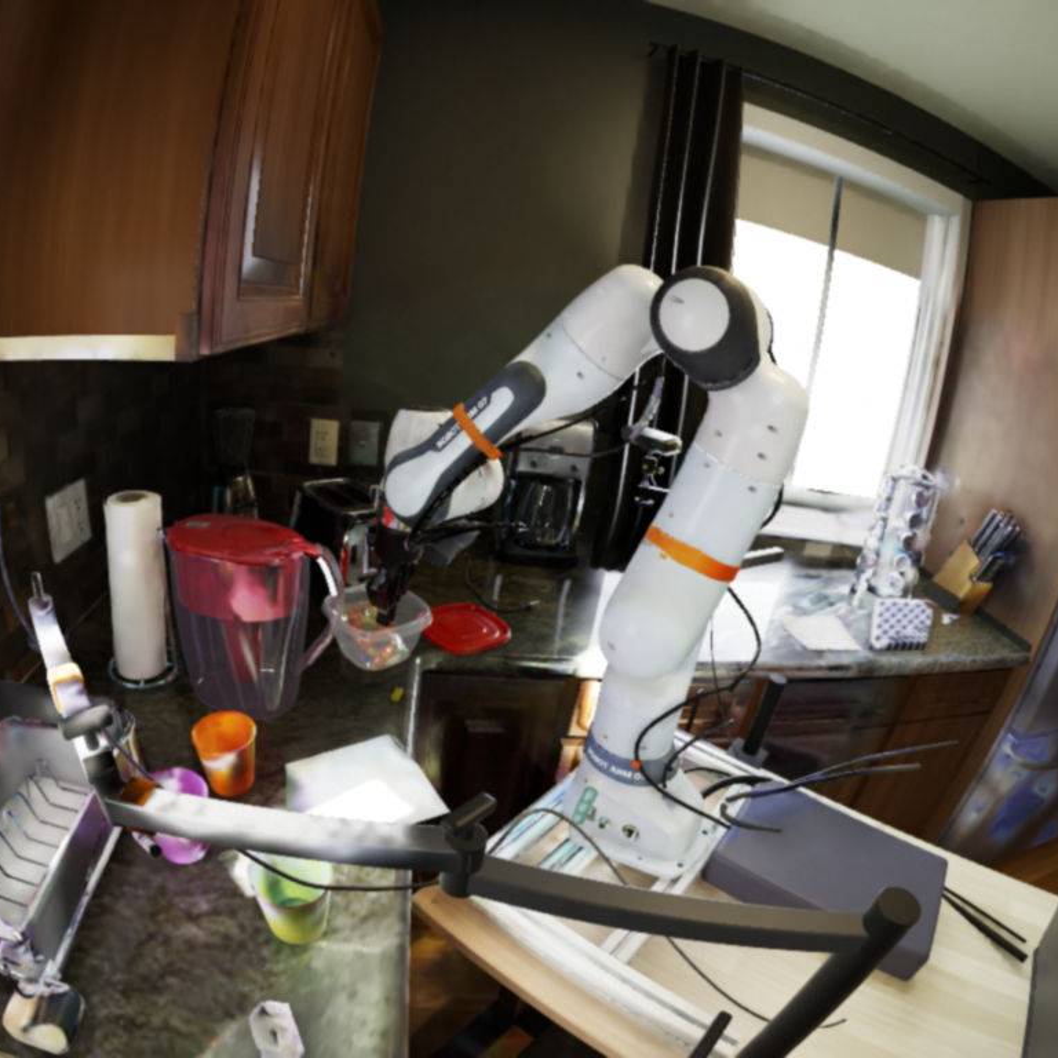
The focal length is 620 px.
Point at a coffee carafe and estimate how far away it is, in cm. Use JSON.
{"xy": [554, 493], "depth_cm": 140.8}
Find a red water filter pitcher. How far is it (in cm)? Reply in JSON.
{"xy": [256, 664], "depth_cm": 76.2}
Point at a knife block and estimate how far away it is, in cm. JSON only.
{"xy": [947, 586], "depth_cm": 147.2}
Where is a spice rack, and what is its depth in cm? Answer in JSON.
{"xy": [897, 577], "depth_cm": 146.5}
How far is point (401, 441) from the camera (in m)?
0.834
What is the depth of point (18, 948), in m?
0.318
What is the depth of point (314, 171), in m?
0.822
